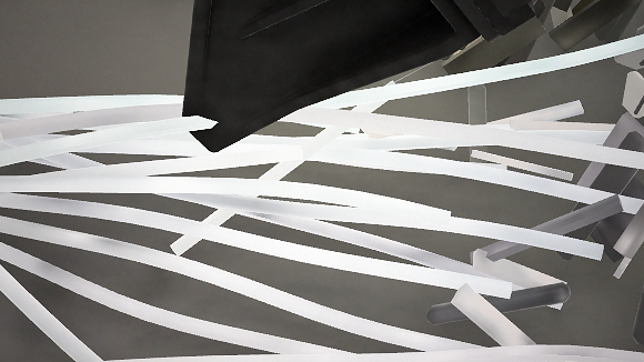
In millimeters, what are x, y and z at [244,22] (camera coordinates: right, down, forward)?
(-17, -36, 250)

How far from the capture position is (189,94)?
264 mm

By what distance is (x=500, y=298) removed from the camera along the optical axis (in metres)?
0.284

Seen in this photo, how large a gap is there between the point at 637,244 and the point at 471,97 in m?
0.087

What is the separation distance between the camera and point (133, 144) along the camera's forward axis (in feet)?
1.030

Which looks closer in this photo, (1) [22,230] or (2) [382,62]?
(2) [382,62]

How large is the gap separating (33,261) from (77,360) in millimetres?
47

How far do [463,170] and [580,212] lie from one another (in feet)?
0.121

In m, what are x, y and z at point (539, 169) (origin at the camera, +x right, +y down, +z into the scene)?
(0.064, -0.003, 0.325)

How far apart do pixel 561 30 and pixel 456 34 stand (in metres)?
0.191

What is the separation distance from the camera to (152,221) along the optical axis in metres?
0.294

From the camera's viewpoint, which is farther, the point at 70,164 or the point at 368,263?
the point at 70,164

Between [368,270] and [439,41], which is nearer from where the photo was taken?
[439,41]

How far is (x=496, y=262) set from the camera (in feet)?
0.969

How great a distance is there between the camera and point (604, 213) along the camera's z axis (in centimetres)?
28.4

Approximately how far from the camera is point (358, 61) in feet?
0.821

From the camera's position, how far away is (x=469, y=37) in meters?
0.229

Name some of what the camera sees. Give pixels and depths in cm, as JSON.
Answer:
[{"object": "long white strip", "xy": [329, 113], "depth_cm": 27.3}]
